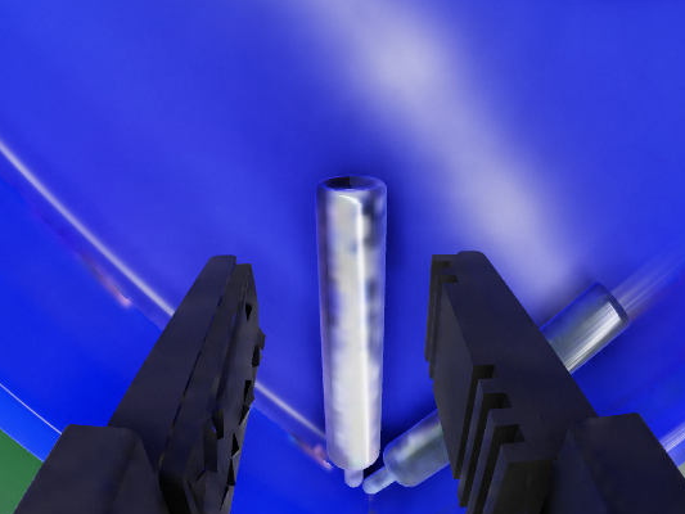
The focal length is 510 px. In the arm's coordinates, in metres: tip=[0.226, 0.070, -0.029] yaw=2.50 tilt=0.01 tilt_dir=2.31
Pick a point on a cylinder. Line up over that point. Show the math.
Cylinder: at (350, 287)
Going straight down, the gripper lands at: (346, 283)
Gap right in the picture ≈ 0.001 m
Gap up in the picture ≈ -0.001 m
Picture right, in the arm's axes = (cos(yaw), sin(yaw)) = (cos(2.50), sin(2.50)) = (-0.801, 0.598)
Picture up, in the arm's axes = (-sin(yaw), cos(yaw)) = (-0.598, -0.801)
Move = gap right * picture right + gap up * picture up = 0.001 * (-0.801, 0.598) + (-0.001) * (-0.598, -0.801) = (0.000, 0.001) m
Goal = tip + move = (0.226, 0.070) + (0.000, 0.001) = (0.226, 0.071) m
Distance to move = sqrt(0.000^2 + 0.001^2) = 0.001 m
Lined up already (within 0.02 m)? 0.001 < 0.02, so yes
